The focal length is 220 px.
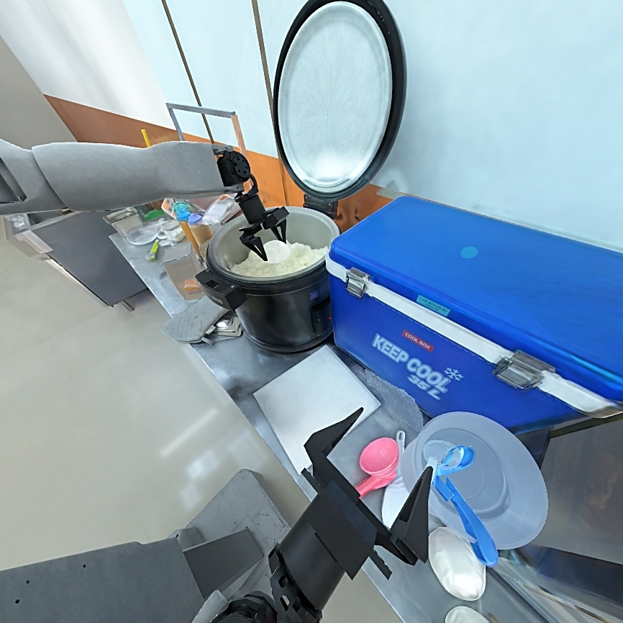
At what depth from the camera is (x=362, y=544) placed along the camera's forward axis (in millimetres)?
132

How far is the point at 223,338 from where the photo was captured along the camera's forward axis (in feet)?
2.648

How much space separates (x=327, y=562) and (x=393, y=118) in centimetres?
72.4

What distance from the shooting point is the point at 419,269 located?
397 mm

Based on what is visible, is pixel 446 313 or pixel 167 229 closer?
pixel 446 313

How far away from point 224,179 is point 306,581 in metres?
0.685

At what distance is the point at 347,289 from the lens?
485 millimetres

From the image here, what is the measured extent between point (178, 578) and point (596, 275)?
0.944 metres

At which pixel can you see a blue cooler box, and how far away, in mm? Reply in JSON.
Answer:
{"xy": [435, 313], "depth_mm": 367}

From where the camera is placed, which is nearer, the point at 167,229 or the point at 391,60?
the point at 391,60

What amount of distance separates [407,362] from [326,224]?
448 mm

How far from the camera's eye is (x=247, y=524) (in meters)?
0.904

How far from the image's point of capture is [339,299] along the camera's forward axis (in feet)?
1.819

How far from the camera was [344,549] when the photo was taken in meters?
0.134

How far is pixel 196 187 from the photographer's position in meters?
0.482

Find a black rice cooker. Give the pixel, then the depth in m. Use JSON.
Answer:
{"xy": [357, 84], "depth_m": 0.517}

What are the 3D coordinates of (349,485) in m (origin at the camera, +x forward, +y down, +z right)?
(0.206, 0.171, 0.038)

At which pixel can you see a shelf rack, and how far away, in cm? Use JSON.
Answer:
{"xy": [230, 115], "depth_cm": 75.9}

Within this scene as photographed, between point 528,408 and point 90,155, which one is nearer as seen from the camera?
point 528,408

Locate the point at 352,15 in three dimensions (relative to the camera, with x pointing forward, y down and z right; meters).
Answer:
(0.468, -0.592, 0.084)
